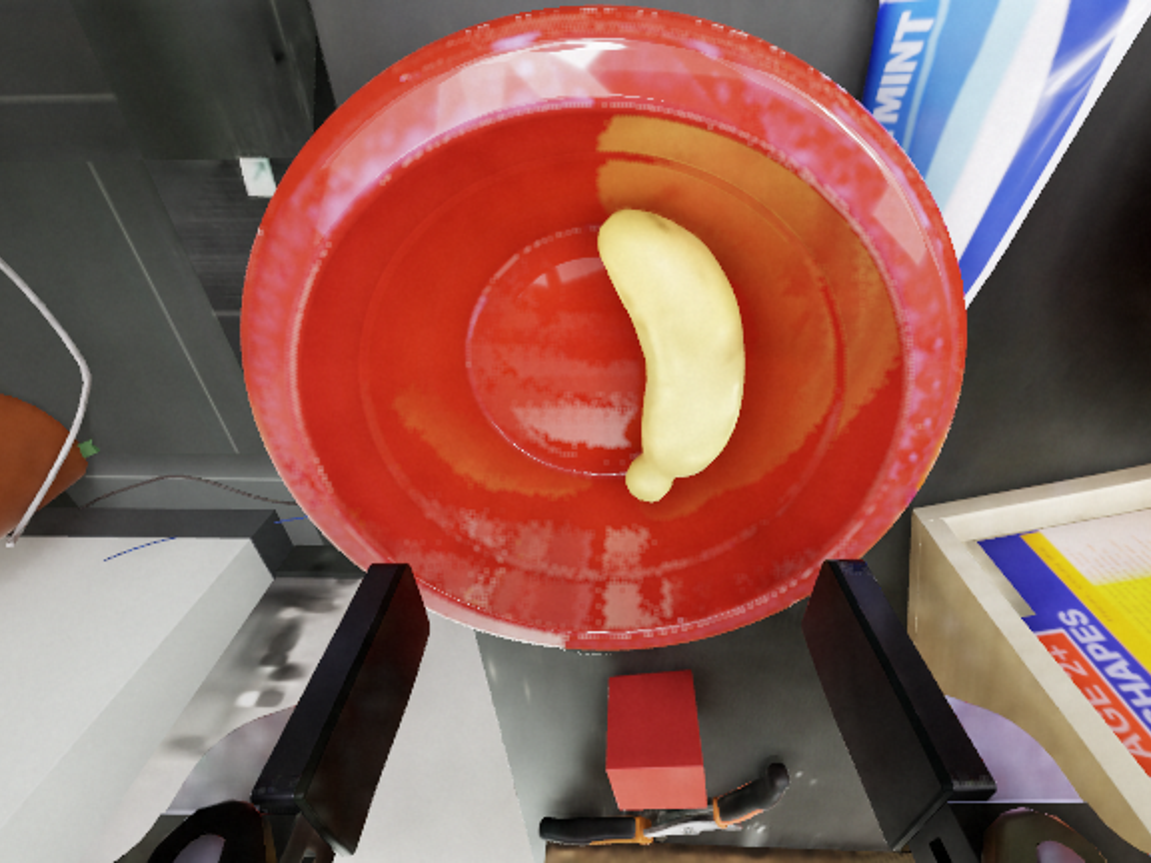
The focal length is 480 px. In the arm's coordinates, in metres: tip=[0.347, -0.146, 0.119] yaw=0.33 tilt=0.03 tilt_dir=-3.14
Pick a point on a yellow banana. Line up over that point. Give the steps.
Yellow banana: pixel (656, 294)
Spot straight below the gripper: (615, 385)
Gap right in the image: about 0.010 m
Gap up in the image: about 0.040 m
Image right, in the arm's axes = (cos(yaw), sin(yaw)) = (cos(0.33), sin(0.33)) = (0.946, 0.324)
Image up, in the arm's axes = (-sin(yaw), cos(yaw)) = (-0.324, 0.946)
Move = gap right * image right + gap up * image up = 0.010 * (0.946, 0.324) + 0.040 * (-0.324, 0.946) = (-0.004, 0.041) m
Target = tip + move = (0.347, -0.146) + (-0.004, 0.041) = (0.343, -0.105) m
Distance to move = sqrt((-0.004)^2 + 0.041^2) = 0.041 m
Lined up to begin with (within 0.02 m)? 0.041 >= 0.02, so no
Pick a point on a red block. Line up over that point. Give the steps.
Red block: pixel (650, 748)
Spot straight below the gripper: (615, 385)
Gap right in the image: about 0.020 m
Gap up in the image: about -0.181 m
Image right, in the arm's axes = (cos(yaw), sin(yaw)) = (cos(0.33), sin(0.33)) = (0.946, 0.324)
Image up, in the arm's axes = (-sin(yaw), cos(yaw)) = (-0.324, 0.946)
Move = gap right * image right + gap up * image up = 0.020 * (0.946, 0.324) + (-0.181) * (-0.324, 0.946) = (0.078, -0.165) m
Target = tip + move = (0.347, -0.146) + (0.078, -0.165) = (0.425, -0.311) m
Distance to move = sqrt(0.078^2 + (-0.165)^2) = 0.183 m
Lined up to begin with (within 0.02 m)? 0.183 >= 0.02, so no
